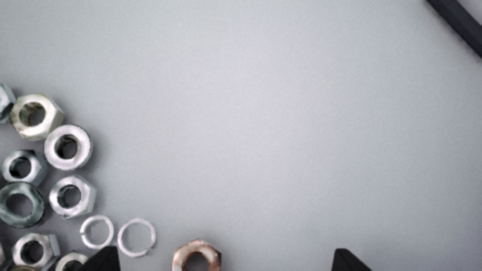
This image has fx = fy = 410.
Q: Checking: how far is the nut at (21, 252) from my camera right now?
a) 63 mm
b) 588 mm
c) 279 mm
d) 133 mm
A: d
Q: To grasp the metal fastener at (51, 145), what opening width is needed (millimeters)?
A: 16 mm.
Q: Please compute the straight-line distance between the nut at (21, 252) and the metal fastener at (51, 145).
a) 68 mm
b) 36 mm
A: b
